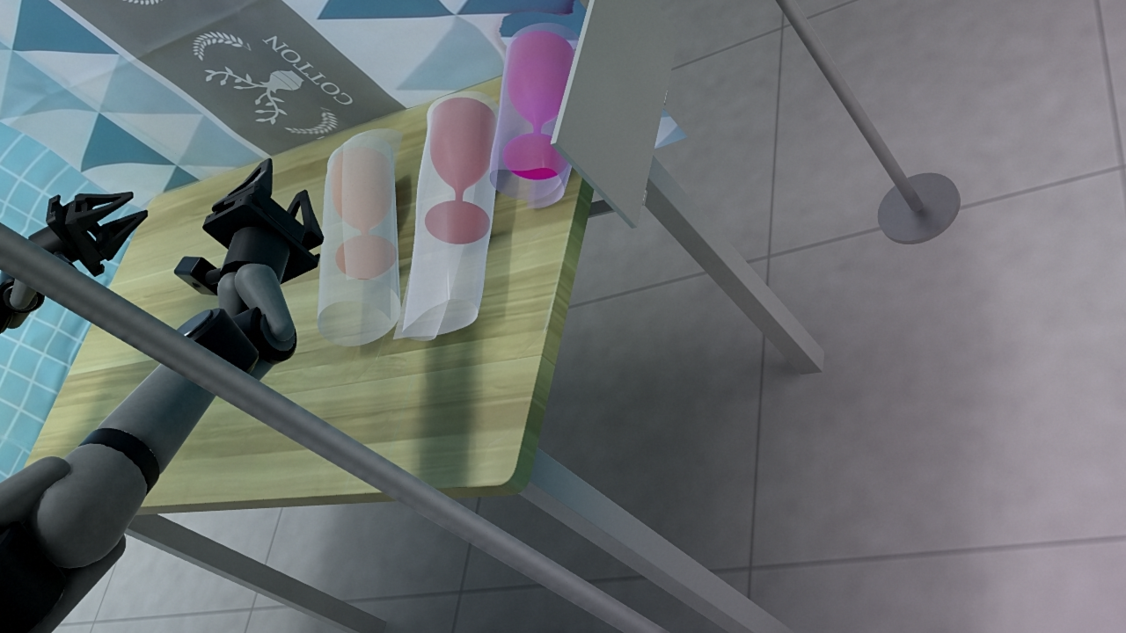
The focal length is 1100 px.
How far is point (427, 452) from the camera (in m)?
1.159
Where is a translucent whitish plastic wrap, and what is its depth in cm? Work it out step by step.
Position in the image: (436, 309)
Opposite edges: (434, 337), (471, 90)
Span in the image = √((471 − 434)² + (337 − 90)²) = 250 px
Physical span ≈ 31.1 cm
Depth = focal length × physical span ÷ span in the image = 1100 × 31.1 ÷ 250 = 136.8 cm
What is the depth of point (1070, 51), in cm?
186.8
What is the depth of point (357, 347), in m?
1.333
